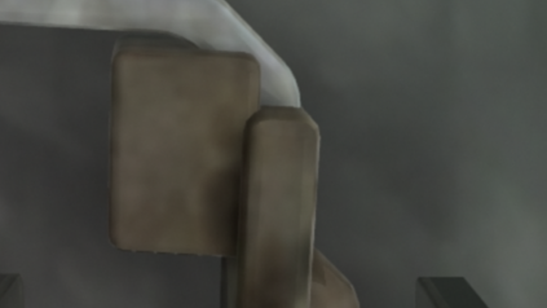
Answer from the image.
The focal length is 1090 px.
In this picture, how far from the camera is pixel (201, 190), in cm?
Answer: around 13.5 cm
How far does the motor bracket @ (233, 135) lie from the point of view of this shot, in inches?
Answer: around 5.3 in
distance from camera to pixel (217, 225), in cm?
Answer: around 13.6 cm
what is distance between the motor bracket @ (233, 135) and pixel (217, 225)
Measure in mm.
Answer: around 12 mm
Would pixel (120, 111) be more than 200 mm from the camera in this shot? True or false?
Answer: false
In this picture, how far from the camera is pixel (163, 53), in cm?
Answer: around 13.3 cm
